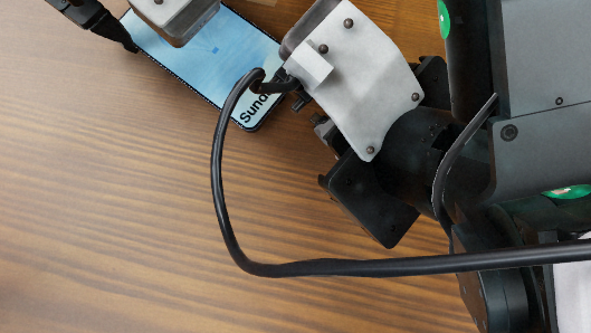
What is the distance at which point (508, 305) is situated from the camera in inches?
7.11

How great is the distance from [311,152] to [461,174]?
184mm

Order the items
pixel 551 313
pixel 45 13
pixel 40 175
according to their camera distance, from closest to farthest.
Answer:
pixel 551 313 → pixel 40 175 → pixel 45 13

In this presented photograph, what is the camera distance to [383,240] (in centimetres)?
33.9

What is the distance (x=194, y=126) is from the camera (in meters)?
0.449

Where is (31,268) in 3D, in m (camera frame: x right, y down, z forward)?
(-0.186, 0.072, 0.433)

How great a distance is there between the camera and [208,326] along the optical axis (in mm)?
408

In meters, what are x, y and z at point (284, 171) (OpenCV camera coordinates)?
(-0.008, 0.004, 0.432)

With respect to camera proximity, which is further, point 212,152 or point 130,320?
point 130,320

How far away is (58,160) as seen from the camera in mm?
453

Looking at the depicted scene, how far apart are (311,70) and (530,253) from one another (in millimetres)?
160

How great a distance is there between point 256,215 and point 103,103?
0.494 ft

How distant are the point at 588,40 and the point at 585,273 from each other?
0.099 meters

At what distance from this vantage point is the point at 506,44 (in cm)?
20.2

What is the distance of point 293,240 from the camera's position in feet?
1.369

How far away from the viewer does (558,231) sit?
0.518 ft

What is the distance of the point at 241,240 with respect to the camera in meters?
0.421

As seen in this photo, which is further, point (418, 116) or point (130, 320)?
point (130, 320)

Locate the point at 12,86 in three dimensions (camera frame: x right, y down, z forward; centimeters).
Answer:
(-22.0, -6.3, 47.4)

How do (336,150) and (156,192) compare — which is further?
(156,192)

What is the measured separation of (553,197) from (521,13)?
6.5 centimetres

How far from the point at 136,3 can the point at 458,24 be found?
0.204 metres

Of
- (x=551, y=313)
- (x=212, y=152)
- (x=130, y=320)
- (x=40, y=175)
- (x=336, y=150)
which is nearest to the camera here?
(x=551, y=313)
